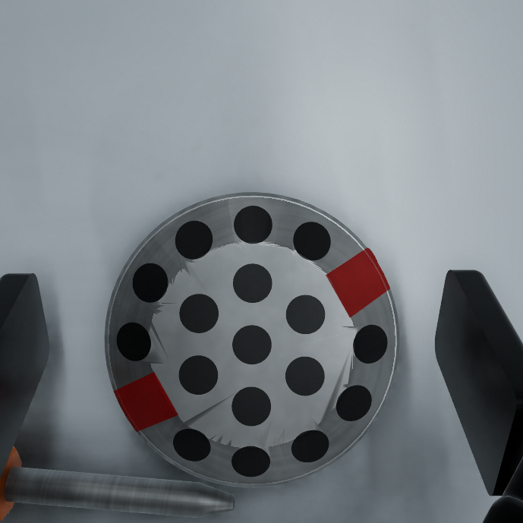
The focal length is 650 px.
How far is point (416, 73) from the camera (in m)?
0.17
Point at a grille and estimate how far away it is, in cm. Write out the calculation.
Location: (229, 348)
Edge pixels: (205, 199), (298, 479)
Size in the image = sqrt((298 - 205)^2 + (479 - 199)^2) = 295 px
Physical size: about 6.2 cm
Depth = focal length * physical size / size in the image = 650 * 6.2 / 295 = 13.7 cm
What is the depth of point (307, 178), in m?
0.17
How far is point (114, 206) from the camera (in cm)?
16.7
